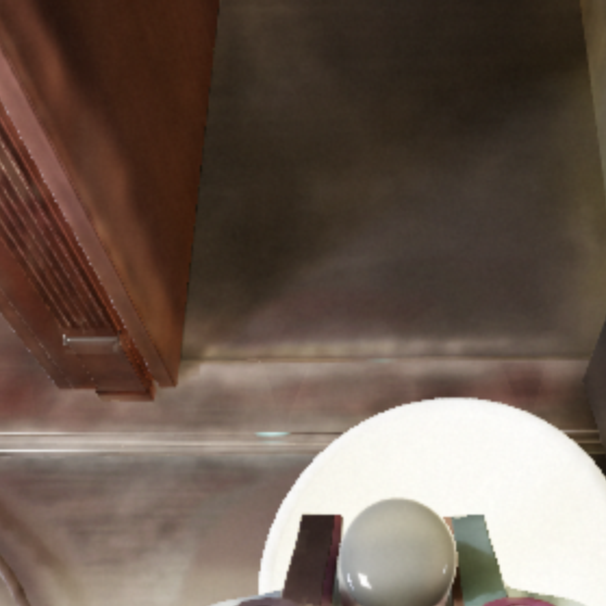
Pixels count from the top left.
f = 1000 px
Q: Tell me the distance between the camera and the spot at pixel (203, 200).
A: around 409 mm
Q: Let me check the distance from the spot at pixel (311, 405) to the spot at pixel (27, 64).
A: around 179 mm
Q: How much distance lies between the spot at pixel (500, 533) and the spot at pixel (87, 563), point to point?
A: around 143 mm
Q: Does the spot at pixel (500, 533) appear deeper in the image than the spot at pixel (3, 546)? Answer yes or no.
A: no
